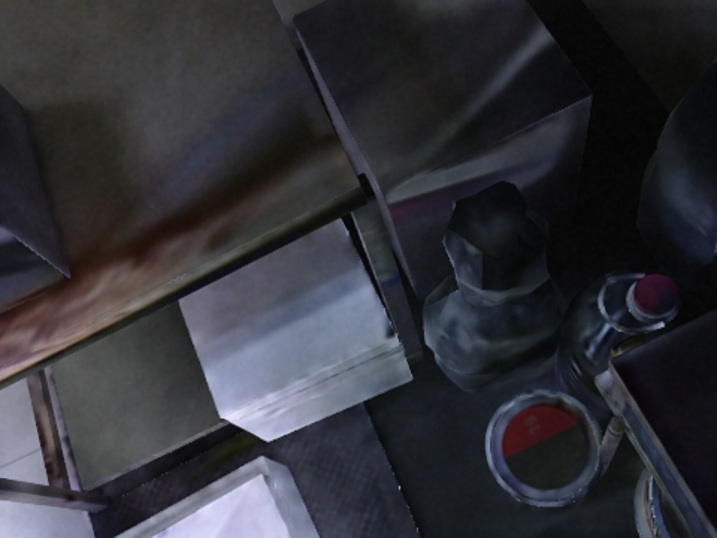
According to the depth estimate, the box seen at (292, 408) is 1.3 metres from the camera.
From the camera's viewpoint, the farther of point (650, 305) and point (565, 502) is point (565, 502).
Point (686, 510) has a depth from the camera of 1.0 metres.
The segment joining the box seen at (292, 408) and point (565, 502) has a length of 0.5 metres.
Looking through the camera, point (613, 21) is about 2.0 metres away.
